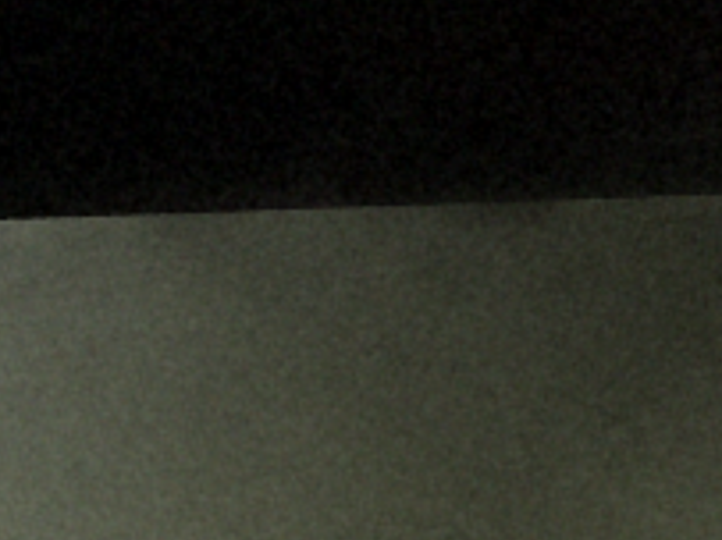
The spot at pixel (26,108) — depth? 11.0 cm.
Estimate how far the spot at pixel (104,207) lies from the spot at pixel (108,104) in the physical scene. 1.2 cm.
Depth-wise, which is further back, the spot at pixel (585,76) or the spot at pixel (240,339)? The spot at pixel (240,339).
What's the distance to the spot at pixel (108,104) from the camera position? 11.0 cm.
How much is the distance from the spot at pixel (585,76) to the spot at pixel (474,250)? 8.3 cm.
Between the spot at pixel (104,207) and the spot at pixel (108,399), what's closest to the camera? The spot at pixel (104,207).
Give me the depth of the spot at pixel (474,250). 19.3 cm.
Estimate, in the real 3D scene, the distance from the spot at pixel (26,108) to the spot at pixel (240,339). 8.4 cm.
